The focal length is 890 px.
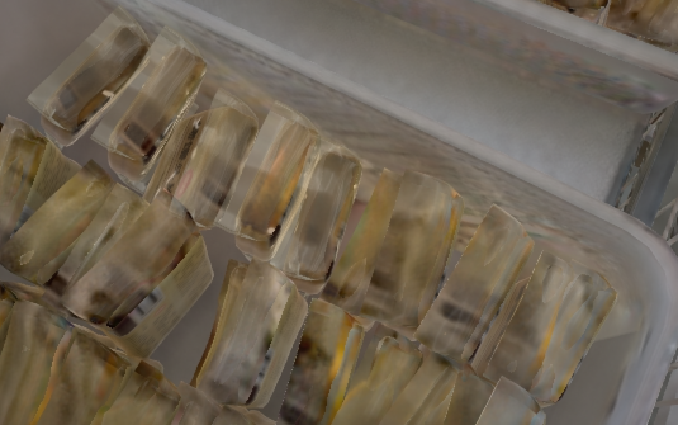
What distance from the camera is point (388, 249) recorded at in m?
0.349

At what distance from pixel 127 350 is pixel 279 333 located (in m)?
0.076

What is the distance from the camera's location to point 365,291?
13.89 inches

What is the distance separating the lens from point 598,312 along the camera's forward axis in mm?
342

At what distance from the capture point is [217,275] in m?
0.417

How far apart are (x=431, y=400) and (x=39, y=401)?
0.145 meters

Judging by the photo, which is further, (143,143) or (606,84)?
(606,84)

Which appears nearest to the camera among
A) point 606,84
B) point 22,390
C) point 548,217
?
point 22,390

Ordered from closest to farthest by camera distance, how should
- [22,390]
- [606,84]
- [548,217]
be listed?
[22,390] → [548,217] → [606,84]

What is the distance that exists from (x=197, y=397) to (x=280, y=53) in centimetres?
13.8

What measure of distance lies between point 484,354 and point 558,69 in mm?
140

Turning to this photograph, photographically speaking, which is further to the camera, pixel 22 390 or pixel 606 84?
pixel 606 84

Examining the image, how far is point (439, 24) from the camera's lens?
0.429 m

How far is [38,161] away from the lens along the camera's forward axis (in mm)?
359

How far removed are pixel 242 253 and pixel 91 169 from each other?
84 mm

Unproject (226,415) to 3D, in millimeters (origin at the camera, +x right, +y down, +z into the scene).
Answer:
(-41, 74, 330)

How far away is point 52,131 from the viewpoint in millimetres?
401

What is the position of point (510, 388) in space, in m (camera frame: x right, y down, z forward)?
(0.063, 0.065, 0.332)

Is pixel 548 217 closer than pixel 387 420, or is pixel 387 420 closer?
pixel 387 420

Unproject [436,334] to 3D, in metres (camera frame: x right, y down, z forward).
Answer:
(0.037, 0.046, 0.340)

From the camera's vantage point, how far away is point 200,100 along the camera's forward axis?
433 mm

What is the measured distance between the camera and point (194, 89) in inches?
14.73

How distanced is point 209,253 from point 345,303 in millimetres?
95
